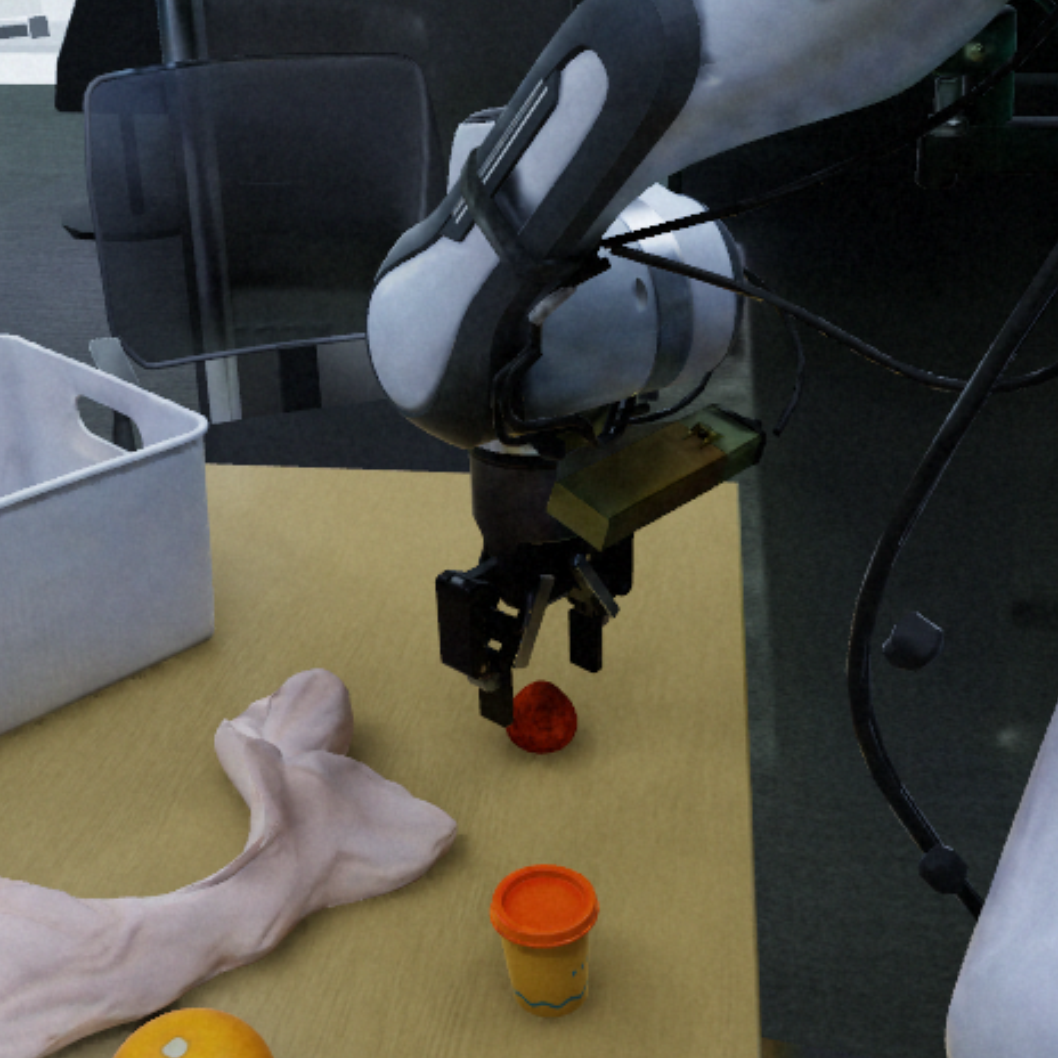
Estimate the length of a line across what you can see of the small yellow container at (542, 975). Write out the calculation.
Physical span ~ 3.7 cm
Opposite edges: (511, 976), (588, 974)
Span in pixels = sqrt((588 - 511)**2 + (976 - 974)**2) = 77 px
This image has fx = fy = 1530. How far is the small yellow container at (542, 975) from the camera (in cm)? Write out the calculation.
Distance from the camera = focal length * physical span / span in pixels = 1530 * 3.7 / 77 = 73.5 cm
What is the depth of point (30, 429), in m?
1.18
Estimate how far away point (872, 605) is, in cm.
42.4
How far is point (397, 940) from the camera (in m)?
0.77
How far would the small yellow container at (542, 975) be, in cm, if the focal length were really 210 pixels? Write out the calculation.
Distance from the camera = focal length * physical span / span in pixels = 210 * 3.7 / 77 = 10.1 cm
